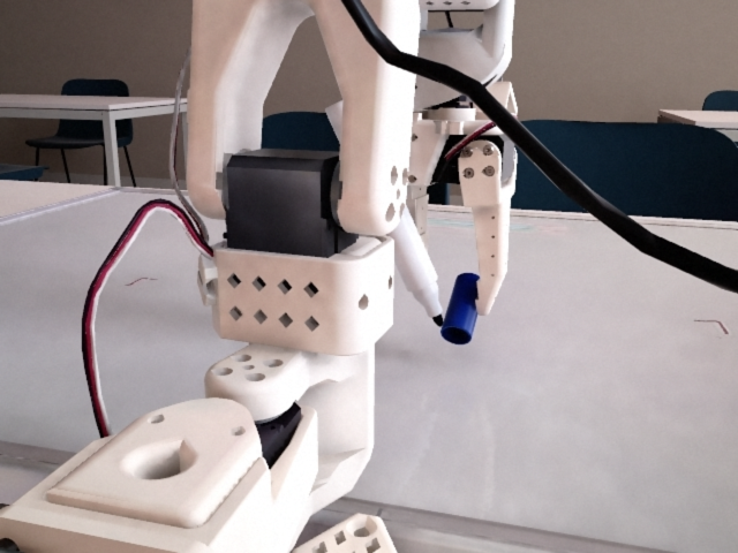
Q1. Which of the point at (317, 402) and the blue cylinder at (461, 313) is the camera farther from?
[a] the point at (317, 402)
[b] the blue cylinder at (461, 313)
A1. b

Q2. Quick one: depth of the point at (495, 366)?
[a] 20 cm
[b] 5 cm
[c] 38 cm
[d] 10 cm
A2. c

Q3. does the camera sit more than 40 cm from the point at (432, 449)
[a] Yes
[b] No
A3. b

Q4. Please give distance of the blue cylinder at (461, 313) from the point at (495, 366).
[a] 7 cm
[b] 3 cm
A4. b

Q5. Which is nearer to the camera, would you say: the point at (642, 377) or the point at (400, 73)?
[a] the point at (400, 73)
[b] the point at (642, 377)
A5. a

